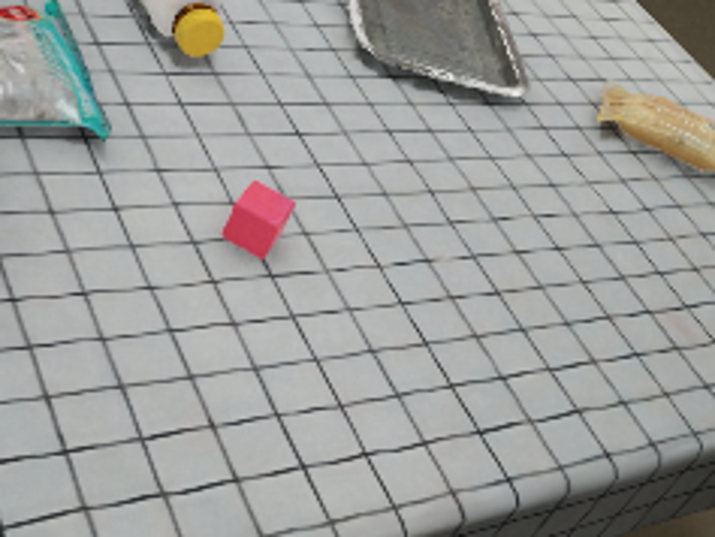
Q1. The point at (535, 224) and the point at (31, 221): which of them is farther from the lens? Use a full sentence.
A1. Comparing the point at (31, 221) and the point at (535, 224), the more distant object is the point at (535, 224).

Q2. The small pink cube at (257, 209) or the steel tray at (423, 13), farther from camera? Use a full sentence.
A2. Of the small pink cube at (257, 209) and the steel tray at (423, 13), the more remote from the camera is the steel tray.

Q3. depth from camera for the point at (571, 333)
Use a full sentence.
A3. Along the camera's viewing axis, the point at (571, 333) is 35.4 in out.

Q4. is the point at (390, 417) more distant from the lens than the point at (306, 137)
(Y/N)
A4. N

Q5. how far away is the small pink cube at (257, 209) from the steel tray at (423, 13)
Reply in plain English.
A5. Straight-line distance, the steel tray at (423, 13) to the small pink cube at (257, 209): 18.0 in.

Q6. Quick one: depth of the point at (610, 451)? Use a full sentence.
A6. From the lens, the point at (610, 451) is about 32.4 in away.

